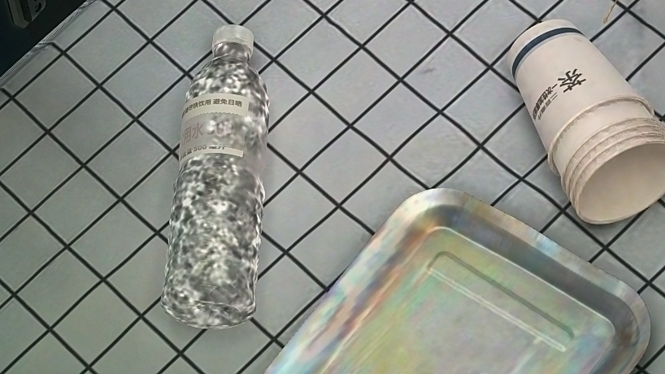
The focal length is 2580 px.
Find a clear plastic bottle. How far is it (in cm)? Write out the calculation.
Pixel: (223, 257)
Opposite edges: (206, 329), (229, 41)
Span in pixels = sqrt((229 - 206)**2 + (329 - 41)**2) = 289 px
True span ~ 19.8 cm
Distance = focal length * true span / span in pixels = 2580 * 19.8 / 289 = 176.8 cm
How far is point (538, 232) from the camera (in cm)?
164.8
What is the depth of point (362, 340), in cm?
163.7
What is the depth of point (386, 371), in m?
1.62
